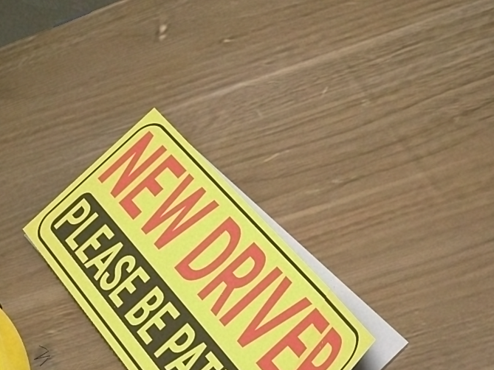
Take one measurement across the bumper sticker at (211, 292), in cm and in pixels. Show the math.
Real size ≈ 10.0 cm
Endpoints: (128, 369), (276, 233)
Size in pixels = √((276 - 128)² + (369 - 233)²) = 201 px
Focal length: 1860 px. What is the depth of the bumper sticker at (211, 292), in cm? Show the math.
Distance = focal length × real size / size in pixels = 1860 × 10.0 / 201 = 92.5 cm
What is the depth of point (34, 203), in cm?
105.2
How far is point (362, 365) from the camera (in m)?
0.85
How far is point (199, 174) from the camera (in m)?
0.98
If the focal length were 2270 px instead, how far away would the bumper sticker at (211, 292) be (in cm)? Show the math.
Distance = focal length × real size / size in pixels = 2270 × 10.0 / 201 = 112.9 cm
